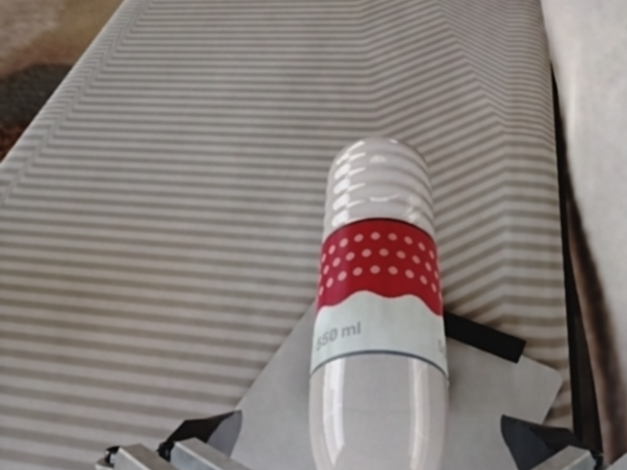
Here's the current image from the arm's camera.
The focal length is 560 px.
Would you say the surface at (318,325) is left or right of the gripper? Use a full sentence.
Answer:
Relative to the end effector, the surface at (318,325) falls on the left.
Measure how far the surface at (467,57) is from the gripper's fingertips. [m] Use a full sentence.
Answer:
The surface at (467,57) is located 0.347 meters from the end effector's fingertips.
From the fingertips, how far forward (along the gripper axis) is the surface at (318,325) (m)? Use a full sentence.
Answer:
Moving straight along its axis, the tool tip reaches the level of the surface at (318,325) after 0.036 meters.
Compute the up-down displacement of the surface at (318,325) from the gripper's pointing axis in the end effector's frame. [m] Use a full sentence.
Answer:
In the end effector frame, the vertical misalignment between the approach axis and the surface at (318,325) is 0.030 meters up.
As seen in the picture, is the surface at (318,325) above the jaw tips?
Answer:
Yes.
